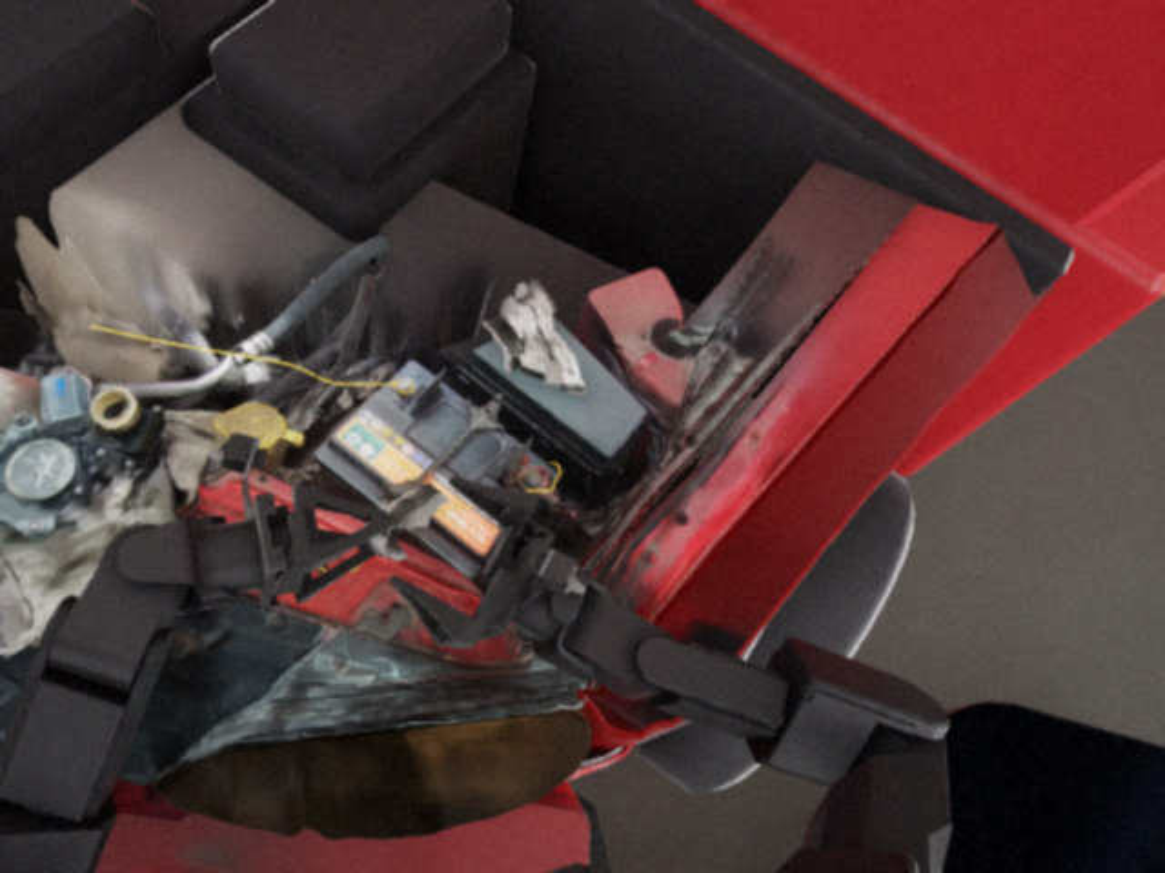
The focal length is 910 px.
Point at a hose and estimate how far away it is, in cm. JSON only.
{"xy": [335, 273], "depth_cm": 115.7}
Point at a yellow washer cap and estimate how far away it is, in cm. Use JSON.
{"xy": [255, 408], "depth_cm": 96.0}
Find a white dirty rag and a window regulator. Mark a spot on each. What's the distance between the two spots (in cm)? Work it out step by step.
White dirty rag: at (537, 344), depth ≈ 106.2 cm
Window regulator: at (95, 437), depth ≈ 89.1 cm
Gap across the image ≈ 44.0 cm
Depth gap = 106.2 − 89.1 = 17.1 cm
Distance = √(gap across the image² + depth gap²) = √(44.0² + 17.1²) = 47.2 cm
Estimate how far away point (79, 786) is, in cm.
65.7
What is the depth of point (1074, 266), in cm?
125.7
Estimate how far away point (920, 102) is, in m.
1.163
